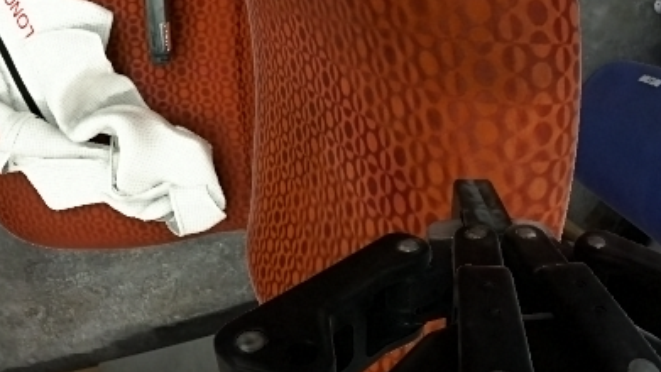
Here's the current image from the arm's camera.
Does the direction the gripper faces take it within 0.04 metres of pixel (398, 227)?
No.
is pixel (494, 125) more right than the gripper fingers
Yes.
Compute the distance along the gripper's forward axis from the finger tips to pixel (494, 125). Tell me briefly.
About 0.072 metres, forward only.
Given the gripper's current pointing direction, how far ahead of the fingertips is pixel (398, 227)? Tell me briefly.
Close to 0.114 metres.
